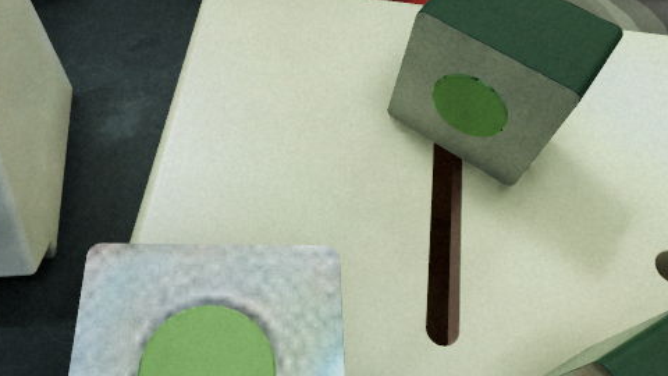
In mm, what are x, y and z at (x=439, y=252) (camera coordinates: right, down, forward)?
(42, 27, 242)

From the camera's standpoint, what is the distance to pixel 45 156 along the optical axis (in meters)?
0.232

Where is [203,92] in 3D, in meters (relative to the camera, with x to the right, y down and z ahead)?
(-0.036, -0.026, 0.154)

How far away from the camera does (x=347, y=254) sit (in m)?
0.136

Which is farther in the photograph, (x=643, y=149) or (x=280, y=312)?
(x=643, y=149)

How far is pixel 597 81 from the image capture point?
0.168 m

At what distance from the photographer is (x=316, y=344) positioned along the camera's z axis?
0.254ft

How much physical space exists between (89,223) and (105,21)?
0.402ft

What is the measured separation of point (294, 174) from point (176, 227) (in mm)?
32

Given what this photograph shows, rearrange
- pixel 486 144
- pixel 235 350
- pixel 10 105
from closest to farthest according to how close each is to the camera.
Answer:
pixel 235 350 < pixel 486 144 < pixel 10 105

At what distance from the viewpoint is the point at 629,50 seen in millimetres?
175

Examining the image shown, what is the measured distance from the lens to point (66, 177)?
25.9cm

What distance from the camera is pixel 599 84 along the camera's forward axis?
0.168m

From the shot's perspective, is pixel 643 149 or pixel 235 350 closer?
pixel 235 350

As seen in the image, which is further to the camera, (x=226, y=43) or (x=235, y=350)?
(x=226, y=43)

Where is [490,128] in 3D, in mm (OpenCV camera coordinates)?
(35, -13, 136)

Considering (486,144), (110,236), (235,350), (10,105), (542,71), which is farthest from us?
(110,236)

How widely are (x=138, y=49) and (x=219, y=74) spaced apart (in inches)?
6.49

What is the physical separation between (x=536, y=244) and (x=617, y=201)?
0.025 meters

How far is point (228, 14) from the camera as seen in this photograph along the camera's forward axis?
168mm

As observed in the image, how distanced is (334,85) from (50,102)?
0.497 feet

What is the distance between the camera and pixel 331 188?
0.472 feet
